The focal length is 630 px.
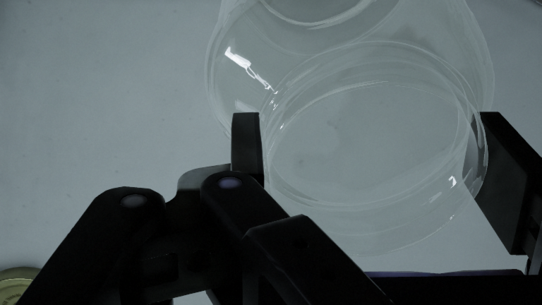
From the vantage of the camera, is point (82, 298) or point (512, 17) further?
point (512, 17)

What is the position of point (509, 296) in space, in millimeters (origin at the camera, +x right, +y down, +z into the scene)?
(38, 23, 99)

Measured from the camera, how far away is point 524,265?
438 mm

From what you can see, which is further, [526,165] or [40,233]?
[40,233]

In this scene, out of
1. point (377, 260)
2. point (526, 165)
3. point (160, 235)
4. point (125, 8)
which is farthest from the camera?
point (377, 260)

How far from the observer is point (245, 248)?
10.7 cm

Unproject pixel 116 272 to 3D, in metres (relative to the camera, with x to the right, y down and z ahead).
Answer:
(-0.025, 0.020, 0.104)

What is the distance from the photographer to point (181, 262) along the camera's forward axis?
0.403ft

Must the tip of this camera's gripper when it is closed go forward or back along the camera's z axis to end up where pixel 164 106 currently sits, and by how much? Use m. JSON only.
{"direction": "forward", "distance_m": 0.172}

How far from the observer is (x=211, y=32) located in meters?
0.32

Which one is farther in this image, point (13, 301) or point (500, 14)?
point (13, 301)

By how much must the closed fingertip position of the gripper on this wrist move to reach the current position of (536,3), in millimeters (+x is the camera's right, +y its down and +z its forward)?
(112, -72, 148)

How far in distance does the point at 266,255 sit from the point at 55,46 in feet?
0.86

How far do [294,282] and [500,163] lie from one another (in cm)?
8.1

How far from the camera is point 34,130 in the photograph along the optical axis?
354mm

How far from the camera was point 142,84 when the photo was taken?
1.115 feet

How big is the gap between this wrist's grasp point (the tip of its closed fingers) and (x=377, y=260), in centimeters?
26.7

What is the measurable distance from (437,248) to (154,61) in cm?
22.6

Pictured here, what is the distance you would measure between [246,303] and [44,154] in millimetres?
284

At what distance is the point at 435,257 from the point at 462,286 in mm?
341

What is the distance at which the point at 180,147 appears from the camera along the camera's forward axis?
1.199 ft

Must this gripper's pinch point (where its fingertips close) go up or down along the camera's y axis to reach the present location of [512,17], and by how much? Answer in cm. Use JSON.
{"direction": "up", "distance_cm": 6.6}

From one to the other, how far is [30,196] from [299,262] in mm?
323

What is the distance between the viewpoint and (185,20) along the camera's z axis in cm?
31.9

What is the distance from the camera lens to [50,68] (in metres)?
0.33

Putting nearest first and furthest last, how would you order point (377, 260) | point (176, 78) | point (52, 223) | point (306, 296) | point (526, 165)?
1. point (306, 296)
2. point (526, 165)
3. point (176, 78)
4. point (52, 223)
5. point (377, 260)

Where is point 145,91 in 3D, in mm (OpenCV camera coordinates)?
(-68, -33, 342)
